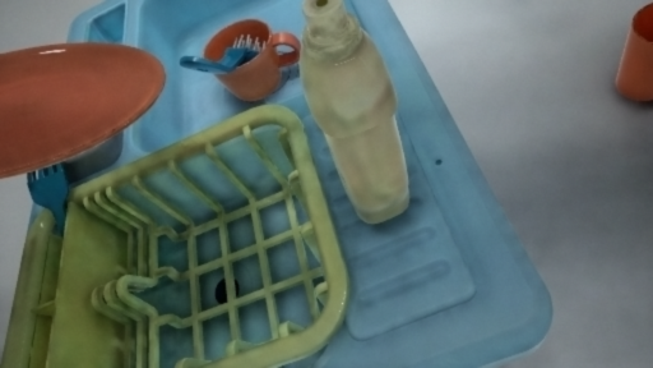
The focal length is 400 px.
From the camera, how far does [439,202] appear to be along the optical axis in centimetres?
17.7

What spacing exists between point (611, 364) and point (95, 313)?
28.4 centimetres

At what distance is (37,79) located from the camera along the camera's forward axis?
168 mm

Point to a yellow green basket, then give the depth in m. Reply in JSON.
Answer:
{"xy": [54, 289], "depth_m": 0.233}

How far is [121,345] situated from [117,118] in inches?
6.04

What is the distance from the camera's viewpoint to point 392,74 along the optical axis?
0.222m

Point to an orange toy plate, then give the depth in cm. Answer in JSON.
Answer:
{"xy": [50, 120], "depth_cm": 14.3}

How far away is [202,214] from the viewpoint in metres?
0.286

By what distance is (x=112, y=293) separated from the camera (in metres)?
0.222

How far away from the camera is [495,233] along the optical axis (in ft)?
0.535

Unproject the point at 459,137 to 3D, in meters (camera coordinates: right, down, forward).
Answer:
(0.064, -0.022, 0.191)

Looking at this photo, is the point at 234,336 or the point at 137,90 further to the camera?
the point at 234,336

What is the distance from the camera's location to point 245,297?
0.791ft

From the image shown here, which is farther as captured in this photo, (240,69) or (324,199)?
(240,69)

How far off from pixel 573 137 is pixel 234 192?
239 millimetres

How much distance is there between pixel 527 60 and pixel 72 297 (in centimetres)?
35.5

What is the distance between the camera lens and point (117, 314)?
23.1 cm

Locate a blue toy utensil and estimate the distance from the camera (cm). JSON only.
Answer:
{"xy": [235, 55], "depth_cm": 30.6}

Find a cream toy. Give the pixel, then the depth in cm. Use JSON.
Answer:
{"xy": [339, 101], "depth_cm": 12.1}

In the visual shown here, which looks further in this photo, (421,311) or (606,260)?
(606,260)

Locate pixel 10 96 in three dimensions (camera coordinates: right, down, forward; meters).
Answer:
(-0.124, -0.034, 0.157)
